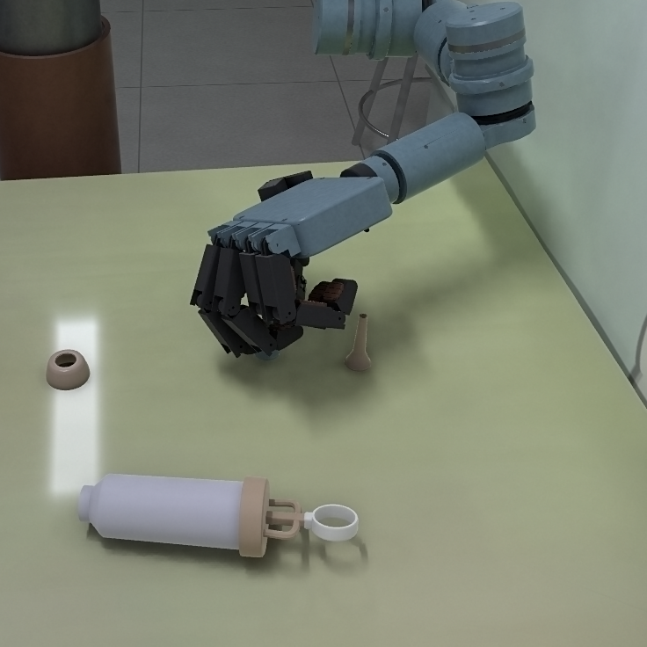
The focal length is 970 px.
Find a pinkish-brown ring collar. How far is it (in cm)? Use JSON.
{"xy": [56, 374], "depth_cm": 81.5}
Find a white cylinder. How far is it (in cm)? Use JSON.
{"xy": [112, 507], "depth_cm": 67.0}
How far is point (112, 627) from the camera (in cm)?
64.1
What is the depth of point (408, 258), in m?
0.960
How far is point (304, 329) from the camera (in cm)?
87.8
